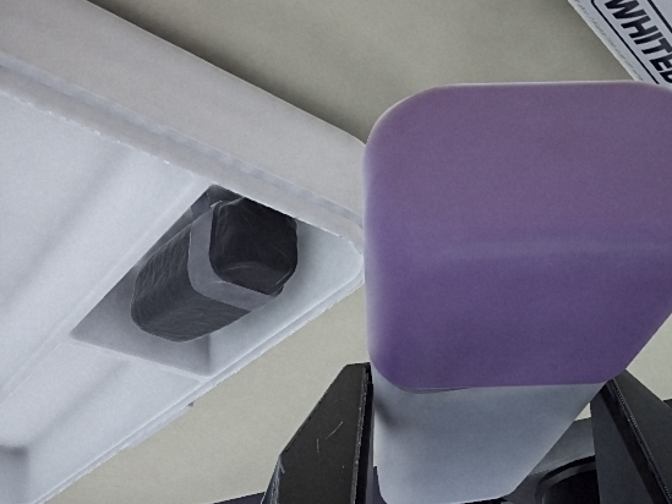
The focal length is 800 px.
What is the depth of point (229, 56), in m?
0.122
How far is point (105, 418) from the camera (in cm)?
21.1
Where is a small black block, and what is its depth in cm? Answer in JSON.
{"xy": [217, 251], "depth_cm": 13.8}
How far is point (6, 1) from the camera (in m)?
0.102
